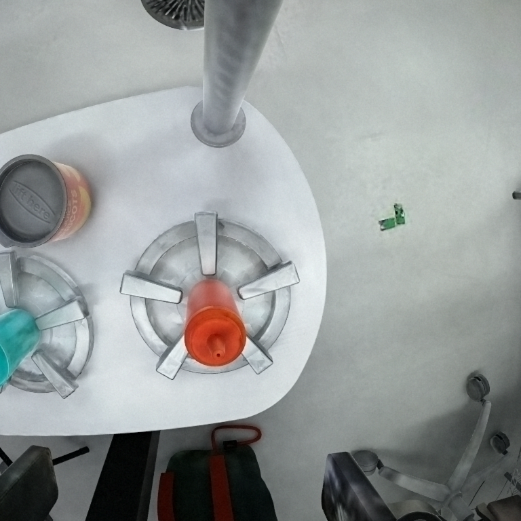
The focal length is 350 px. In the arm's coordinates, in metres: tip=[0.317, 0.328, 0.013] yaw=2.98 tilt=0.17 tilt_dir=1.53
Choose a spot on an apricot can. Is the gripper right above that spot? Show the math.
Apricot can: pixel (70, 174)
Where the gripper would land: (195, 358)
Gap right in the picture ~ -0.093 m
Gap up in the picture ~ 0.110 m
Picture right, in the arm's axes = (cos(yaw), sin(yaw)) = (cos(2.98), sin(2.98)) = (-0.987, 0.161)
Picture up, in the arm's axes = (-sin(yaw), cos(yaw)) = (-0.161, -0.987)
Move = gap right * picture right + gap up * picture up = -0.093 * (-0.987, 0.161) + 0.110 * (-0.161, -0.987) = (0.074, -0.124) m
Target = tip + move = (0.317, 0.328) + (0.074, -0.124) = (0.391, 0.204) m
Distance to move = sqrt(0.074**2 + (-0.124)**2) = 0.144 m
Lined up (within 0.02 m)? 0.144 >= 0.02, so no
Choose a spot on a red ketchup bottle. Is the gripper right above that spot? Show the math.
Red ketchup bottle: pixel (211, 292)
Where the gripper would land: (195, 358)
Gap right in the picture ~ 0.010 m
Gap up in the picture ~ 0.029 m
Picture right, in the arm's axes = (cos(yaw), sin(yaw)) = (cos(2.98), sin(2.98)) = (-0.987, 0.161)
Picture up, in the arm's axes = (-sin(yaw), cos(yaw)) = (-0.161, -0.987)
Move = gap right * picture right + gap up * picture up = 0.010 * (-0.987, 0.161) + 0.029 * (-0.161, -0.987) = (-0.015, -0.027) m
Target = tip + move = (0.317, 0.328) + (-0.015, -0.027) = (0.302, 0.301) m
Distance to move = sqrt((-0.015)**2 + (-0.027)**2) = 0.031 m
Lined up (within 0.02 m)? 0.031 >= 0.02, so no
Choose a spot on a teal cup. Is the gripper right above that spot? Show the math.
Teal cup: pixel (9, 338)
Where the gripper would land: (195, 358)
Gap right in the picture ~ -0.138 m
Gap up in the picture ~ -0.006 m (measured in the arm's xy plane; from this camera angle, the point appears above the landing spot)
Picture right, in the arm's axes = (cos(yaw), sin(yaw)) = (cos(2.98), sin(2.98)) = (-0.987, 0.161)
Picture up, in the arm's axes = (-sin(yaw), cos(yaw)) = (-0.161, -0.987)
Move = gap right * picture right + gap up * picture up = -0.138 * (-0.987, 0.161) + (-0.006) * (-0.161, -0.987) = (0.137, -0.016) m
Target = tip + move = (0.317, 0.328) + (0.137, -0.016) = (0.454, 0.312) m
Distance to move = sqrt(0.137**2 + (-0.016)**2) = 0.138 m
Lined up (within 0.02 m)? 0.138 >= 0.02, so no
